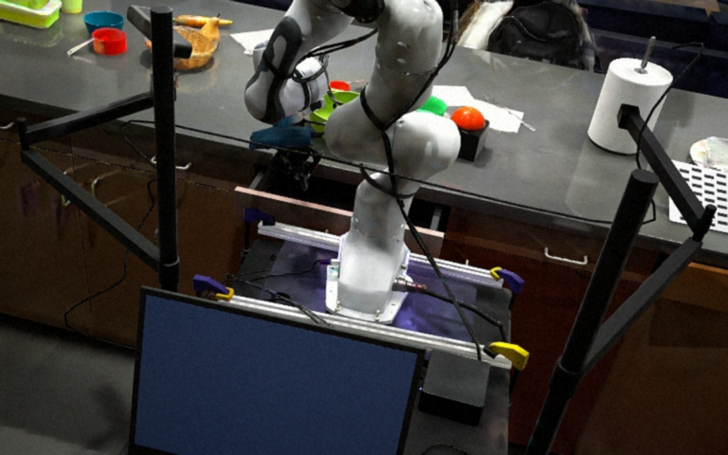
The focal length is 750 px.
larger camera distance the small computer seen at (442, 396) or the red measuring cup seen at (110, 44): the red measuring cup
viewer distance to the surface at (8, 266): 233 centimeters
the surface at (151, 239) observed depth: 214 centimeters
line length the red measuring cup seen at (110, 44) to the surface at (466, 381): 148 centimeters
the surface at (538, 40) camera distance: 259 centimeters
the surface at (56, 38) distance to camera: 226 centimeters
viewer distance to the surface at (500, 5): 268 centimeters
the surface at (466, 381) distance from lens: 136 centimeters
